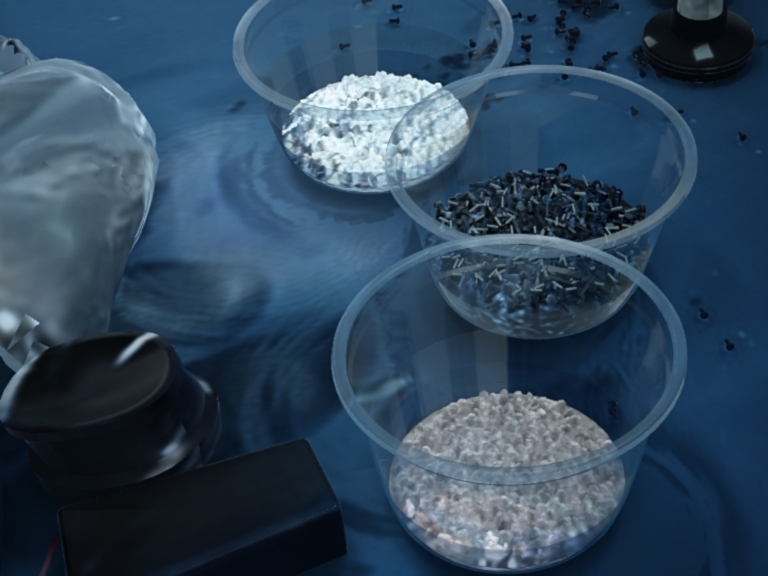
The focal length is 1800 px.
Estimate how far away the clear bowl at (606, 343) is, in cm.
75.8
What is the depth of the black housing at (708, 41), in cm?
96.3
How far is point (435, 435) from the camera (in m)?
0.755
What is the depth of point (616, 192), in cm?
84.5
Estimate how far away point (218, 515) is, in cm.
71.5
